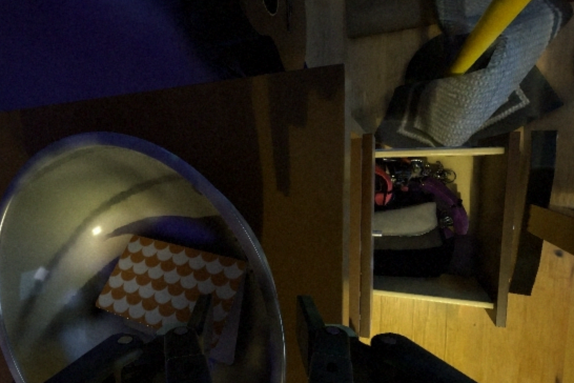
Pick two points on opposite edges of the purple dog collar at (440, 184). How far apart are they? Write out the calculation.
Physical size ~ 14.3 cm
Endpoints: (425, 165), (467, 218)
Size in pixels = sqrt((467 - 425)**2 + (218 - 165)**2) = 68 px
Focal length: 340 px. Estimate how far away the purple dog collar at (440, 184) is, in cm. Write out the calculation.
Depth = focal length * physical size / size in pixels = 340 * 14.3 / 68 = 71.5 cm
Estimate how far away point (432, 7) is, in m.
1.38
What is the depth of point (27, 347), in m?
0.22
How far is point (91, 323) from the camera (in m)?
0.25
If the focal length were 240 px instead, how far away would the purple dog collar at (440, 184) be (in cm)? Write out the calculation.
Depth = focal length * physical size / size in pixels = 240 * 14.3 / 68 = 50.5 cm
